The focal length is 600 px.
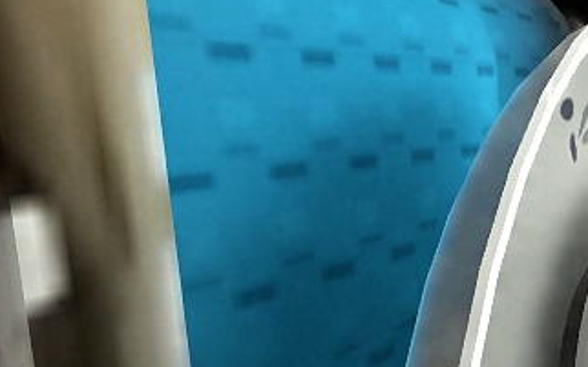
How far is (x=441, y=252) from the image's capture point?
0.07 meters

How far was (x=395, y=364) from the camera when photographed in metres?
0.16

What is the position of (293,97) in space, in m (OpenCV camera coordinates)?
(0.000, -0.019, 0.140)

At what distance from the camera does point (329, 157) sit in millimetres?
146

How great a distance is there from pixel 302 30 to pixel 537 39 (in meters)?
0.11

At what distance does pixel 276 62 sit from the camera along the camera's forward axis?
0.451 feet

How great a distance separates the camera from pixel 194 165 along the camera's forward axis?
12.5cm

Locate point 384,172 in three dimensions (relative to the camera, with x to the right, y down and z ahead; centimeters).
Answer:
(2.4, -0.3, 15.8)

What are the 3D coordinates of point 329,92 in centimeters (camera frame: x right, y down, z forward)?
(0.9, -2.2, 14.7)

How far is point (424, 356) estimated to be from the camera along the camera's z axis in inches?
2.56

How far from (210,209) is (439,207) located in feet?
0.24

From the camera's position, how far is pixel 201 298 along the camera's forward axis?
126 millimetres

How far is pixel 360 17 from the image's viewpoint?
0.509 feet

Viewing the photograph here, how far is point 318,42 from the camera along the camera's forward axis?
145 mm
